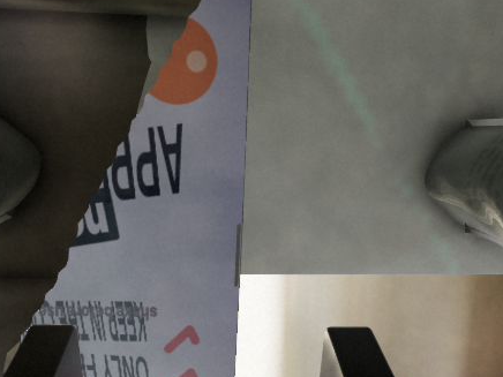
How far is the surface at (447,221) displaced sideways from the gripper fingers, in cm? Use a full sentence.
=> The left/right displacement of the surface at (447,221) relative to the tool tip is 13 cm to the right.
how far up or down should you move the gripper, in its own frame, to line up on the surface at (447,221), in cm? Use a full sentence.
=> In the tool frame, the vertical correction needed to align with the surface at (447,221) is 5 cm down.
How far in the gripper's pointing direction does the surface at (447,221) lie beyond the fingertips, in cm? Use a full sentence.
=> The fingertips would draw level with the surface at (447,221) after a forward move of 18 cm.
